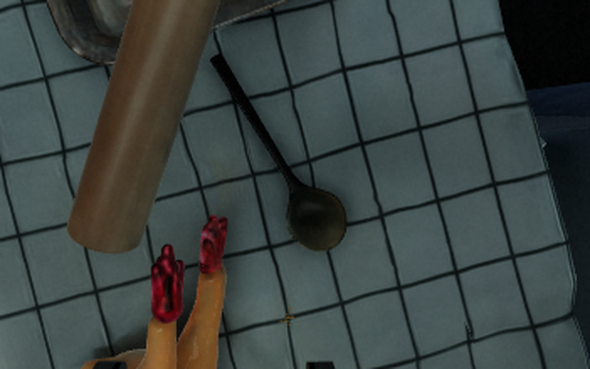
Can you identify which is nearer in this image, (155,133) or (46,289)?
(155,133)

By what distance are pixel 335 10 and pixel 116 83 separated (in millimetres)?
174

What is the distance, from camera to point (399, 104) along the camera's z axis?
0.28 meters

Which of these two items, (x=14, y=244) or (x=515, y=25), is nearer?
(x=14, y=244)

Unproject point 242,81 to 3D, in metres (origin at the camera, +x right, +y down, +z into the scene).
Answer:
(-0.033, -0.066, 0.263)

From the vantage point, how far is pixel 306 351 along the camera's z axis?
0.29 m

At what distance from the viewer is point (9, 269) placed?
0.858ft

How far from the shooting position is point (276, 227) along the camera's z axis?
27.8 cm

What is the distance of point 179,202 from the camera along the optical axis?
0.27 m

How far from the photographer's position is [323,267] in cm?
28.5

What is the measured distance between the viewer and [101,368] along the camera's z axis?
0.11 m

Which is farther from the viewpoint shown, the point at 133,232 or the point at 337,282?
the point at 337,282

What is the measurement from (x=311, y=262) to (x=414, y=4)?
0.577 feet

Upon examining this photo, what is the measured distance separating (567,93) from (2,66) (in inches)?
30.17

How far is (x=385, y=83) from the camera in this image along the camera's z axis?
274 millimetres

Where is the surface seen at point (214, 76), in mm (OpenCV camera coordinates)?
(-51, -69, 261)

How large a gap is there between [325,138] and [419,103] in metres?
0.06
